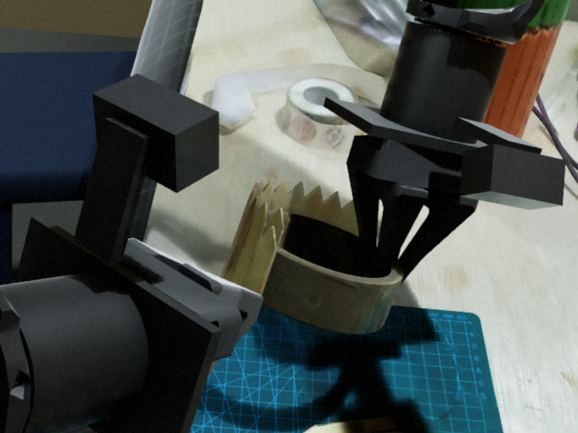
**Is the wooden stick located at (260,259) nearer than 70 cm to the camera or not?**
Yes

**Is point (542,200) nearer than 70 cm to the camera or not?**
Yes

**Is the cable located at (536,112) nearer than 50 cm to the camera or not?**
No

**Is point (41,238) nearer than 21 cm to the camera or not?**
No

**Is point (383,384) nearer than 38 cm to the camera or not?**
No

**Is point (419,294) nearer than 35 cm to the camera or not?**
No

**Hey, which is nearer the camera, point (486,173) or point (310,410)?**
point (486,173)

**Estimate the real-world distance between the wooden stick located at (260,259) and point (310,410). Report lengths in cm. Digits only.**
14.0

